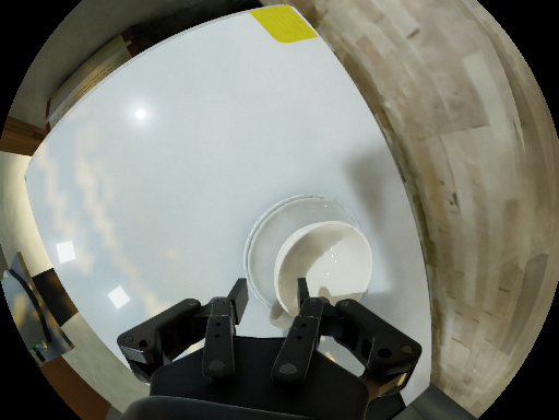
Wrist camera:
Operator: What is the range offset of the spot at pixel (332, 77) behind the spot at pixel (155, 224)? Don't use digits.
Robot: thirty-eight millimetres
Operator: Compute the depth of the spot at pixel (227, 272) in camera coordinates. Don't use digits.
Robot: two hundred thirty-seven millimetres
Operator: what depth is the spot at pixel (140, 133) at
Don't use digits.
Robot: two hundred millimetres
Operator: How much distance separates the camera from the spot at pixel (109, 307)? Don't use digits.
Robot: one hundred ninety-eight millimetres
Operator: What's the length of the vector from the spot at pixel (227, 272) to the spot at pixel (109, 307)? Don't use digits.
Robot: two hundred eleven millimetres
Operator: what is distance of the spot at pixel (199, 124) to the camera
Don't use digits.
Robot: two hundred seventeen millimetres
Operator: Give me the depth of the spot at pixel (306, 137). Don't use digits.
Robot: two hundred forty-eight millimetres
